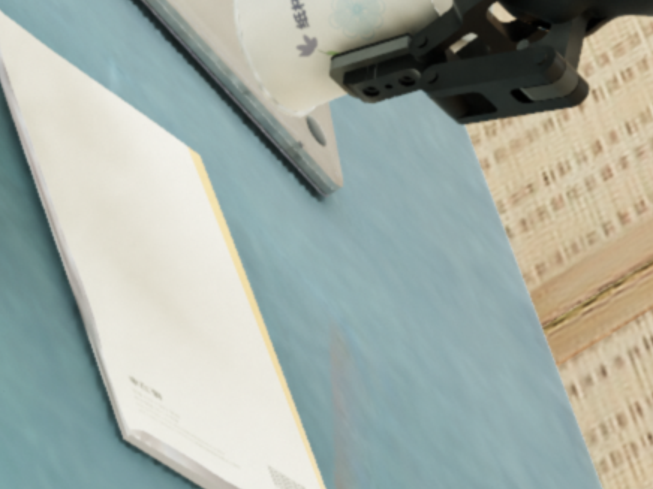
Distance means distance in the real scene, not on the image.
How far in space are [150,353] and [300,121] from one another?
341 millimetres

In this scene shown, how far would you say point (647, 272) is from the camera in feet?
7.573

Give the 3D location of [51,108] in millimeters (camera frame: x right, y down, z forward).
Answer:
(-106, -52, 1504)

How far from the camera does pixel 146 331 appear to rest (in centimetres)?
144.8

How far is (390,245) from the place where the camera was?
1826mm

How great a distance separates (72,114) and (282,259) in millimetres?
184

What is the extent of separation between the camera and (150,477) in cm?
139.5

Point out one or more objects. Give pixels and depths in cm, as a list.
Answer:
- white notebook (217, 350): 150.0 cm

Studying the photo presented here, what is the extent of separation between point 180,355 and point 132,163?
111 millimetres

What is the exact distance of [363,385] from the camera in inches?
65.83

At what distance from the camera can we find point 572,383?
230.0 cm

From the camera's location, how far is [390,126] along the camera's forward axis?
76.70 inches

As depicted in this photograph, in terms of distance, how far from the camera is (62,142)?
1491 millimetres

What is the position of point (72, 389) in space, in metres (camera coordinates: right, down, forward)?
(-0.090, 0.051, 1.379)
